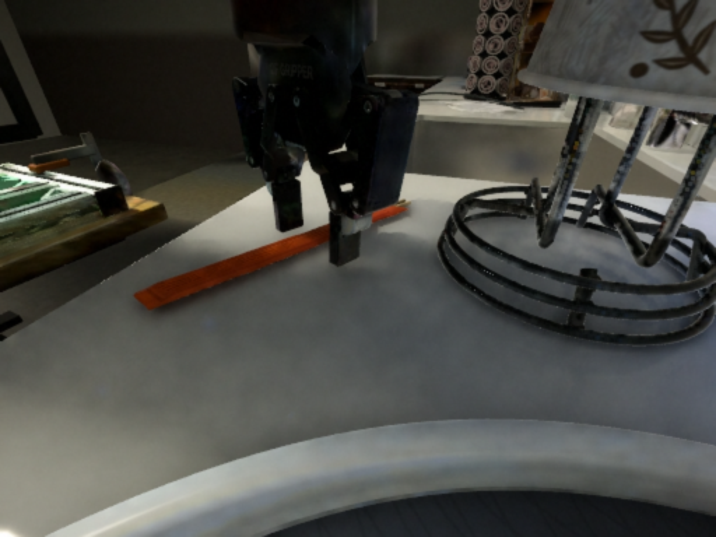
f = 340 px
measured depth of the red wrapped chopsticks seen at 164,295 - 0.190 m.
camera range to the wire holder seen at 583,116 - 0.137 m.
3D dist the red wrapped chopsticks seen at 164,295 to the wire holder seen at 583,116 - 0.222 m.
